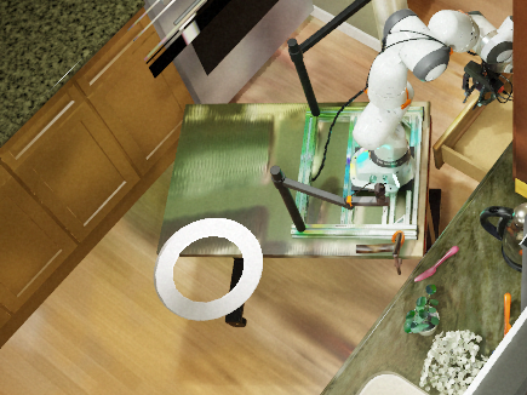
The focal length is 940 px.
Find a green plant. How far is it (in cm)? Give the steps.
Pixel: (424, 315)
Opposite edges: (419, 333), (425, 297)
Span in the image = sqrt((425 - 419)^2 + (333 - 297)^2) = 36 px
Physical span: about 10.5 cm
Distance = focal length * physical span / span in the image = 940 * 10.5 / 36 = 274.2 cm
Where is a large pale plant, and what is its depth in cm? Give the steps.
Pixel: (457, 375)
Opposite edges: (433, 386), (473, 332)
Span in the image = sqrt((473 - 433)^2 + (386 - 332)^2) = 67 px
Physical span: about 18.4 cm
Distance = focal length * physical span / span in the image = 940 * 18.4 / 67 = 258.1 cm
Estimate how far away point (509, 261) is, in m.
2.820
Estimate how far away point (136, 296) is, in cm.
396.2
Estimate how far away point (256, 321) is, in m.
3.844
